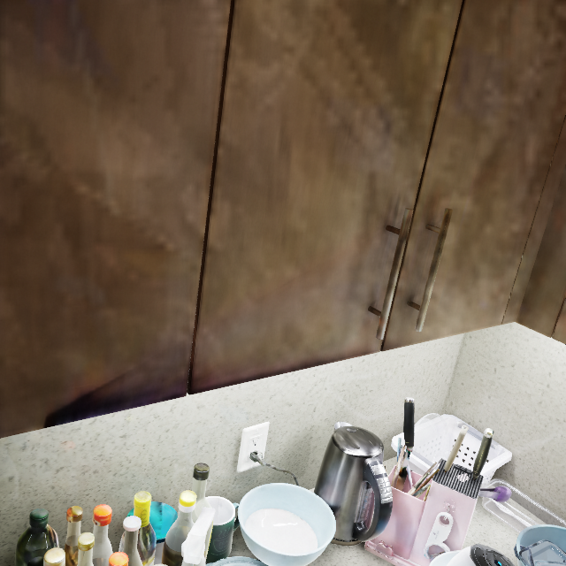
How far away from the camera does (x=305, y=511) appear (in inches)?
52.16

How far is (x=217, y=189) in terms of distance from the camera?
64.5 centimetres

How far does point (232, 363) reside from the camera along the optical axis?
75.4cm

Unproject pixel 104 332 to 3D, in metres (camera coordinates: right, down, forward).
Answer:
(-0.197, 0.054, 0.623)

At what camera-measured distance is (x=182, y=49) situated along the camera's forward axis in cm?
56.3

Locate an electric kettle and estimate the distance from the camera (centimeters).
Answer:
[363,492], 127.0 centimeters

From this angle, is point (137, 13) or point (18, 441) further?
point (18, 441)

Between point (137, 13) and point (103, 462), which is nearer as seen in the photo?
point (137, 13)

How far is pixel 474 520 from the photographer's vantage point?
1468mm

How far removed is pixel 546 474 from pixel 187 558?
1036mm

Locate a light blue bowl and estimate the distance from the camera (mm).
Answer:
(323, 516), 1290 mm

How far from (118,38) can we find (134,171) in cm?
12.5

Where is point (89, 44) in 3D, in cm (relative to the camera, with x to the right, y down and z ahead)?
(-17.5, -21.6, 51.0)

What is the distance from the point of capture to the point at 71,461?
101.2 cm

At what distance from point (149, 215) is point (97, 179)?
0.223 ft

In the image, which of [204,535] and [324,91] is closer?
[324,91]

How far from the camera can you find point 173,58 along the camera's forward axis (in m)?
0.561

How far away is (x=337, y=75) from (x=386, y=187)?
0.613 feet

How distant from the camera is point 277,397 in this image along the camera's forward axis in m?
1.276
